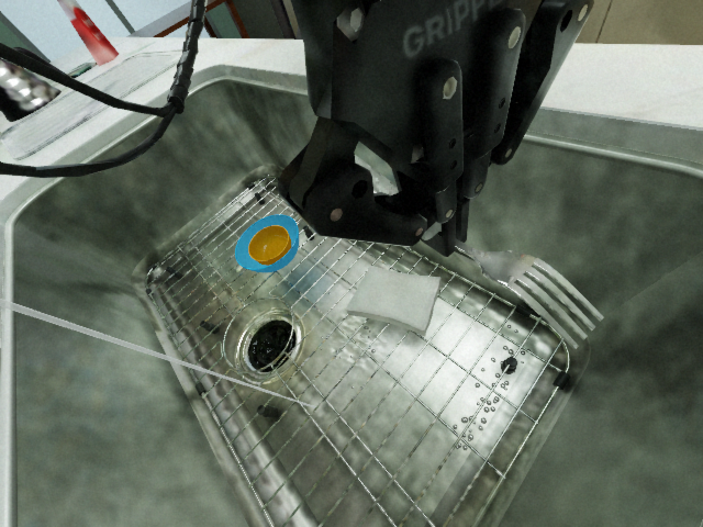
Find the depth of the fork seen at <517, 266>. Round it. 0.13 m
Would you say the red packet seen at <73, 7> sits under 0.36 m away from the camera? Write 1 for yes and 0 for no. 0
Depth estimate for the white sponge seen at <388, 293>, please. Round it. 0.36 m
Find the depth of the blue bowl seen at <263, 223>. Round it. 0.50 m
how far away is pixel <441, 12> from the camera in this shot
Round it. 0.07 m
whether the sink rack seen at <557, 383> is farther from the viewer than pixel <617, 511>
Write 1 for yes and 0 for no. 1
Give me the depth of pixel <603, 20>. Round it. 0.99 m
Report the point-to-point distance between the red packet seen at <73, 7> and the fork seen at <517, 266>. Round it. 1.29 m
